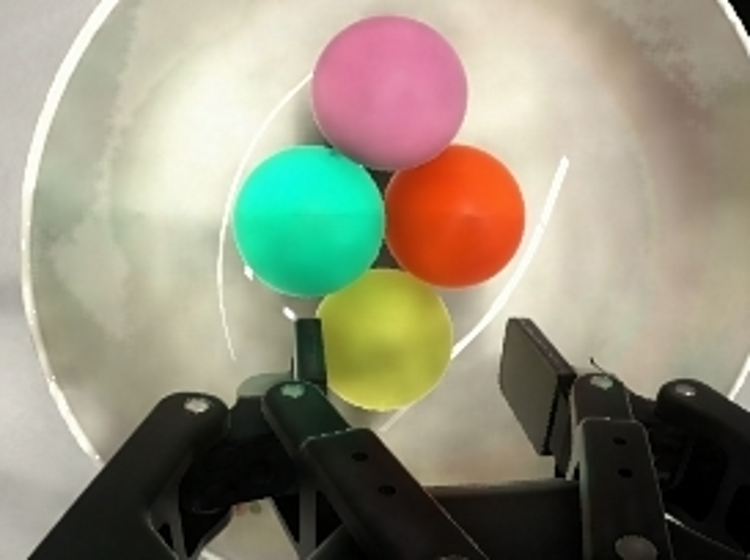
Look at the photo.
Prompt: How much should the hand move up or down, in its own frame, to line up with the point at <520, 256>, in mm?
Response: Go 17 millimeters up.

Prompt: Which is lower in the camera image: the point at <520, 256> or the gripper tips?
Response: The gripper tips are lower in the camera image.

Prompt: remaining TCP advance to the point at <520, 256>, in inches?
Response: About 1 inch.

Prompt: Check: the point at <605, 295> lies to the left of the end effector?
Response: No.

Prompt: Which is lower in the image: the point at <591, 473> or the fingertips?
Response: In the image, the point at <591, 473> appears lower than the fingertips.

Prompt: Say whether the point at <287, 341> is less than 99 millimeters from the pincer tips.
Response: Yes.

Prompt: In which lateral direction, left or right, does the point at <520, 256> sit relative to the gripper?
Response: Right!

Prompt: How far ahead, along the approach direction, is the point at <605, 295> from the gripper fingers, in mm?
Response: Around 11 millimeters forward.

